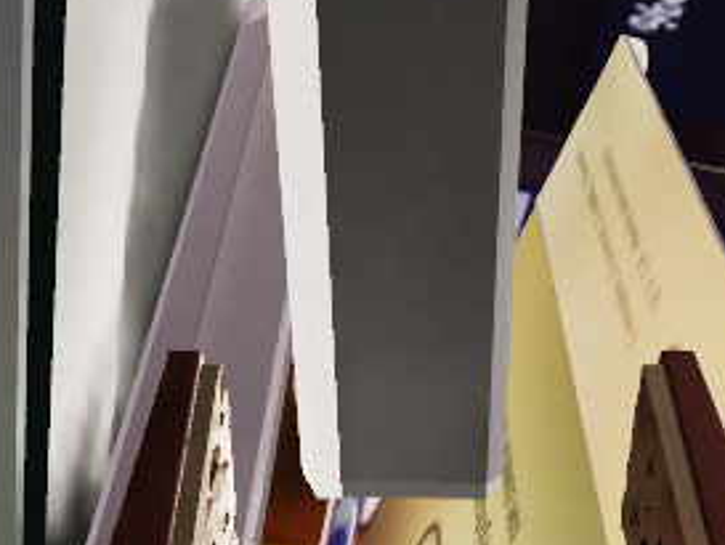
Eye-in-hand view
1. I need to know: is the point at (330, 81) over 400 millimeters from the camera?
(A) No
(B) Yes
(A)
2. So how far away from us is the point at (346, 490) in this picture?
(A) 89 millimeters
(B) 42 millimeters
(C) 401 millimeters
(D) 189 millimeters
(D)
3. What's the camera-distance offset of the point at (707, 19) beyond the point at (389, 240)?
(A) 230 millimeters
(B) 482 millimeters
(B)
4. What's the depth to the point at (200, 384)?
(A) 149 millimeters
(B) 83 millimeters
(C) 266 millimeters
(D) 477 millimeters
(A)
